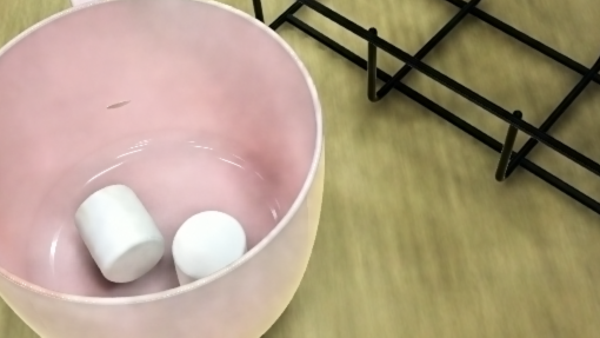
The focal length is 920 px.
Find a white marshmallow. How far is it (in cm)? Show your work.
Pixel: (115, 234)
Edge pixels: (95, 192), (144, 274)
Size in pixels = sqrt((144 - 95)^2 + (274 - 192)^2) = 96 px
True size: about 3.7 cm
Distance from the camera = focal length * true size / size in pixels = 920 * 3.7 / 96 = 35.5 cm
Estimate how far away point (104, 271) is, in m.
0.345
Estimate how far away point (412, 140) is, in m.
0.405
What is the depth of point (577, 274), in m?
0.364
